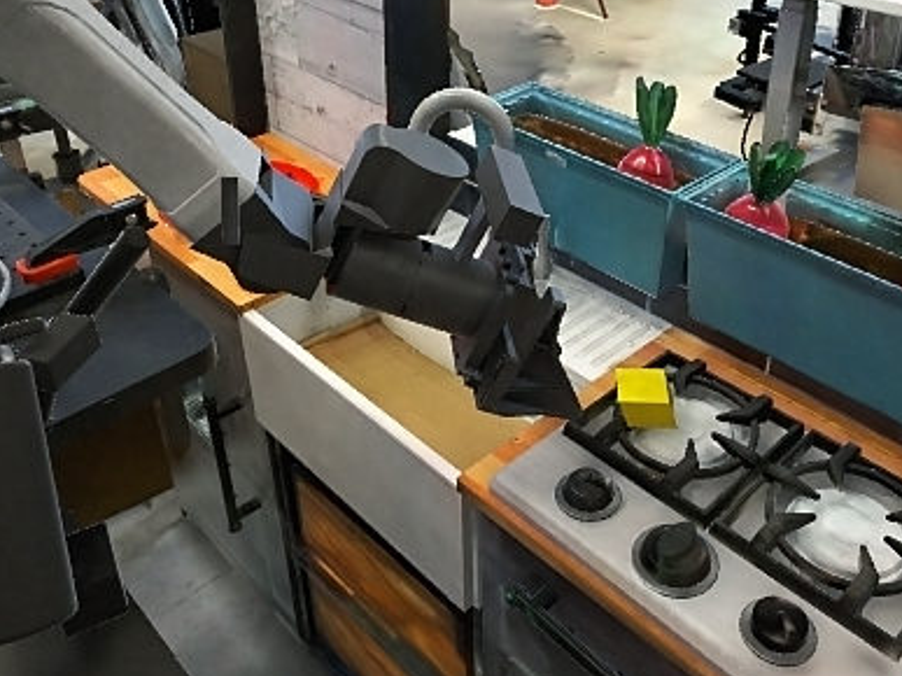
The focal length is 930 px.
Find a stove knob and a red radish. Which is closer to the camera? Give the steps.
Stove knob: at (663, 551), depth: about 62.3 cm
Red radish: at (777, 169), depth: about 73.7 cm
Comparison: 62.3 < 73.7
Closer: stove knob
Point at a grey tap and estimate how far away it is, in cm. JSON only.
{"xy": [499, 129], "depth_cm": 86.1}
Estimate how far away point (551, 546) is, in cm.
67.0
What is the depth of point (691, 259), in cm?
80.3
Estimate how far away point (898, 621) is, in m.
0.603
